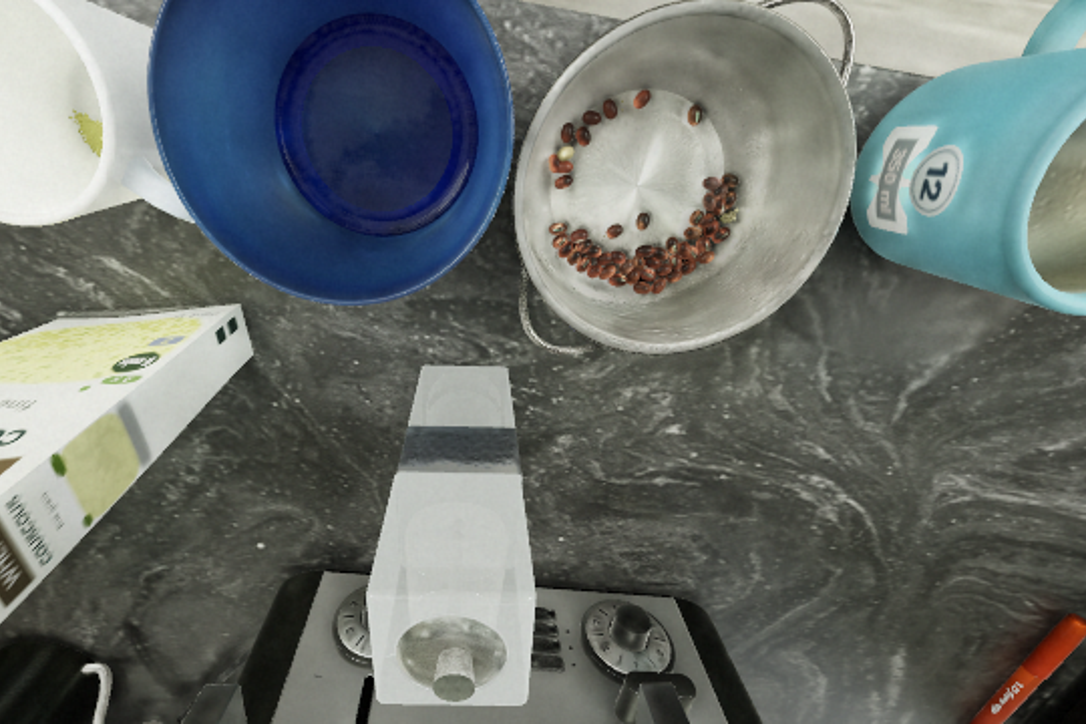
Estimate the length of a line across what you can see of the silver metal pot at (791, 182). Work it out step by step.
Real size ≈ 12.1 cm
Edges: (513, 177), (854, 177)
Apparent size = 854 − 513 = 341 px
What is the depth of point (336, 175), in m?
0.177
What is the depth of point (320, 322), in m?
0.264
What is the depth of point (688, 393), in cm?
28.0
